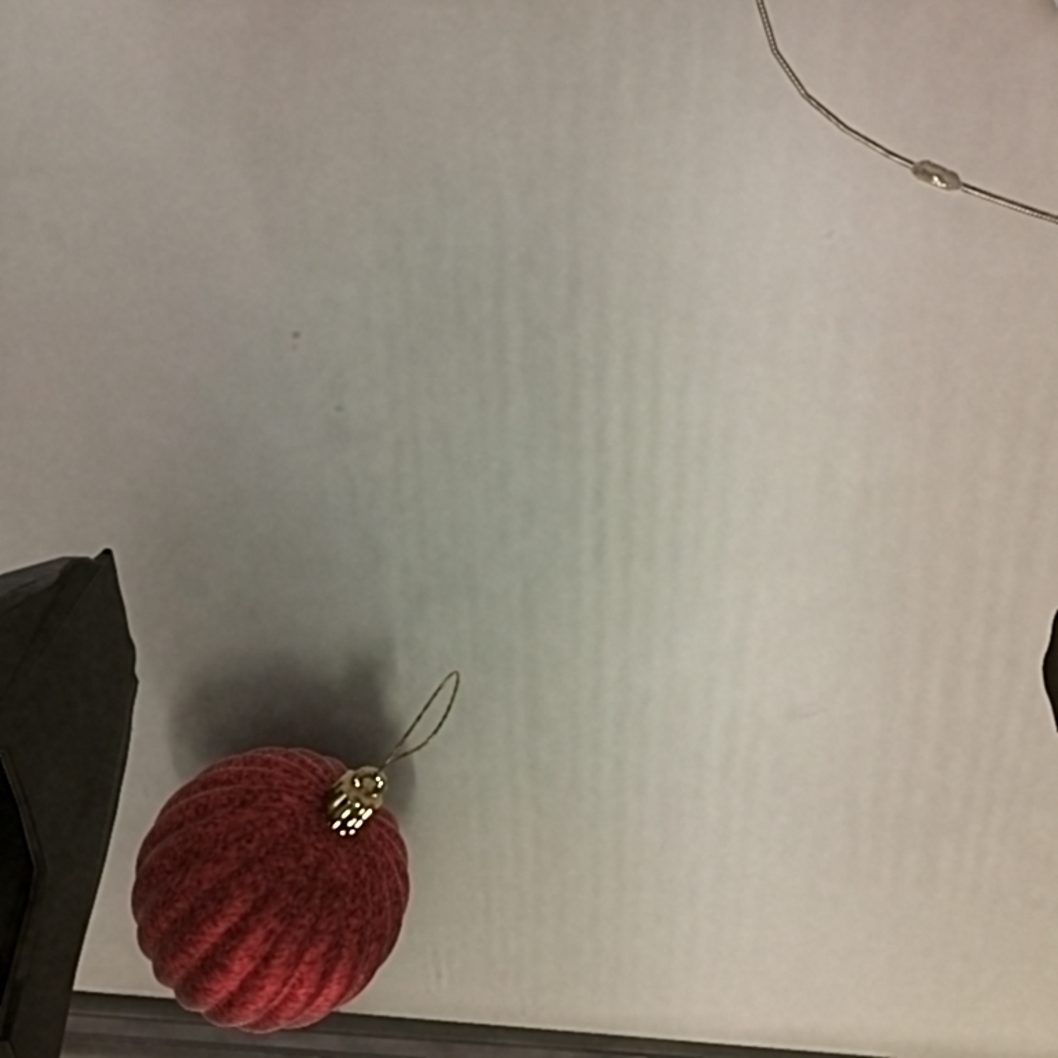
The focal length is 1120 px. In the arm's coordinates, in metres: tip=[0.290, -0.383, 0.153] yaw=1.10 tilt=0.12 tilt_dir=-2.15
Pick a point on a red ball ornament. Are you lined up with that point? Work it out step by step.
Red ball ornament: at (291, 880)
Where the gripper would land: (637, 260)
Offset right in the image ≈ -0.060 m
Offset up in the image ≈ -0.110 m
Image right, in the arm's axes = (cos(yaw), sin(yaw)) = (cos(1.10), sin(1.10)) = (0.454, 0.891)
Image up, in the arm's axes = (-sin(yaw), cos(yaw)) = (-0.891, 0.454)
Move = offset right × image right + offset up × image up = -0.060 × (0.454, 0.891) + (-0.110) × (-0.891, 0.454) = (0.071, -0.103) m
Target = tip + move = (0.290, -0.383) + (0.071, -0.103) = (0.361, -0.486) m
Length of the move = √(0.071² + (-0.103)²) = 0.125 m
Lined up (within 0.02 m)? 0.125 ≥ 0.02, so no
